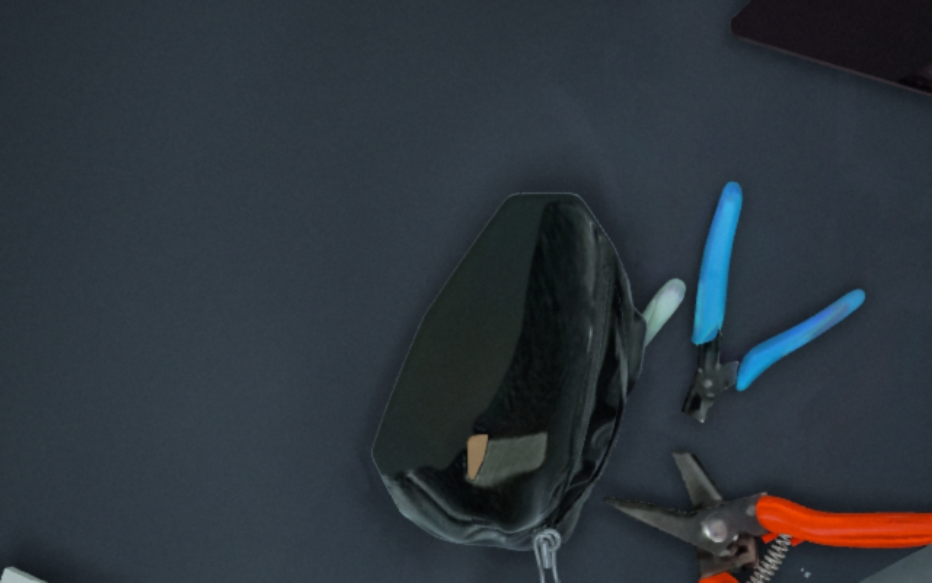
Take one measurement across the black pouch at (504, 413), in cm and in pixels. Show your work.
Real span ≈ 17.4 cm
Edges: (453, 542), (588, 208)
Span in the image = √((588 - 453)² + (542 - 208)²) = 360 px
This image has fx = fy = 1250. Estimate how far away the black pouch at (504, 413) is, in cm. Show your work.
Depth = focal length · real span / span in the image = 1250 · 17.4 / 360 = 60.4 cm
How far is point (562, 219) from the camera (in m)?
0.612
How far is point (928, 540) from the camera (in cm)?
59.5
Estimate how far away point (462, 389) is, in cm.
60.0
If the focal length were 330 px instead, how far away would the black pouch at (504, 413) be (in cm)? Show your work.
Depth = focal length · real span / span in the image = 330 · 17.4 / 360 = 15.9 cm
